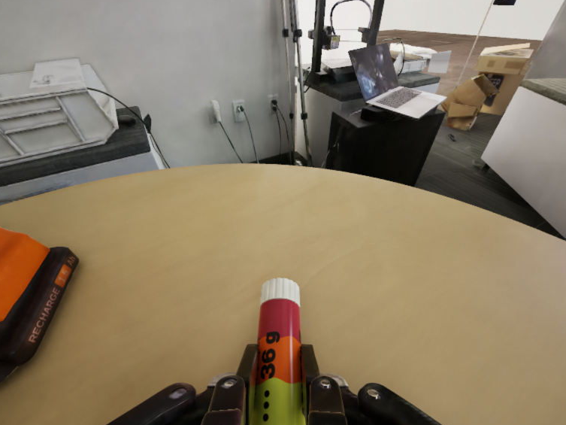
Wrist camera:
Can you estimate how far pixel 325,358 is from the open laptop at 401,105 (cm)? Approx. 116.0cm
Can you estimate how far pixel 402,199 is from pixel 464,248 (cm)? Approx. 9.2cm
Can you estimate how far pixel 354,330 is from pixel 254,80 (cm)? Approx. 144.8cm
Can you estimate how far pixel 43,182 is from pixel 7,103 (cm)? Approx. 22.8cm
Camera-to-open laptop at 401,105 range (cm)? Approx. 104.4cm
